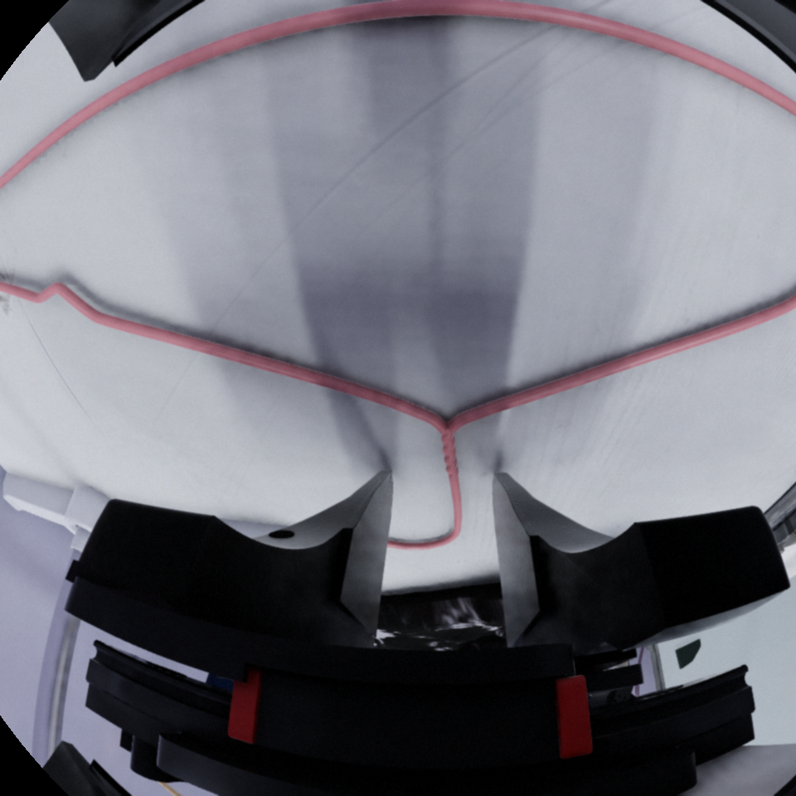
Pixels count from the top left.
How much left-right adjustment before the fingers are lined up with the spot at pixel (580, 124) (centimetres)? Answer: 3.3 centimetres to the right
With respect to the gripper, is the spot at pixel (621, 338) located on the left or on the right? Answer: right
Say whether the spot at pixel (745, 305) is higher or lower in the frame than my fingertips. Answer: higher
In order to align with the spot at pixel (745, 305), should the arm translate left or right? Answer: right
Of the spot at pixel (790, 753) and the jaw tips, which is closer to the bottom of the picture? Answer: the spot at pixel (790, 753)
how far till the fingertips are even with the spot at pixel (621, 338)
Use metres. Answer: 0.007 metres
